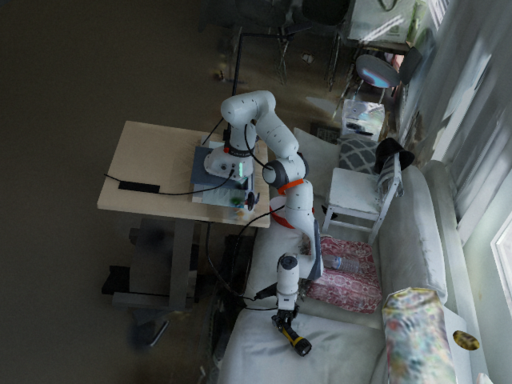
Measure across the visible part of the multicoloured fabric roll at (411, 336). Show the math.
Physical span ≈ 21.3 cm
Opposite edges: (385, 339), (446, 334)
Span in pixels = √((446 - 385)² + (339 - 334)²) = 61 px
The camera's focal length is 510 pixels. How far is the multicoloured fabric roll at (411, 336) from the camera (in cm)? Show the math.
Depth = focal length × physical span / span in pixels = 510 × 21.3 / 61 = 178.1 cm
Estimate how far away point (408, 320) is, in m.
1.859
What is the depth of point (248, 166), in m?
2.290
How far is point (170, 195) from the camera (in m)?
2.174
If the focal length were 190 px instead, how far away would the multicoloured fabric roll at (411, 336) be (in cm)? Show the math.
Depth = focal length × physical span / span in pixels = 190 × 21.3 / 61 = 66.3 cm
